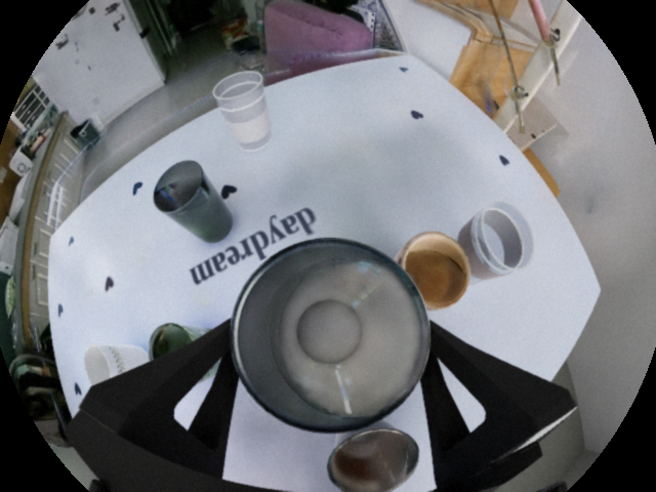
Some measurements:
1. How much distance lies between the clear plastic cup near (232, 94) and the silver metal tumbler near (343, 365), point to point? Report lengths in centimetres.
Around 39.4 cm, point to point.
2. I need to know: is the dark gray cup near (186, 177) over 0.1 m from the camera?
Yes.
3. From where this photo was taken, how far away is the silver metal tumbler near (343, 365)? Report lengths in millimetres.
158 mm or so.
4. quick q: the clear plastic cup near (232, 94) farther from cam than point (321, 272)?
Yes.
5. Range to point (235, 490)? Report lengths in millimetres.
The depth is 22 mm.
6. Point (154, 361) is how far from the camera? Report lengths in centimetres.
Maybe 5.2 cm.
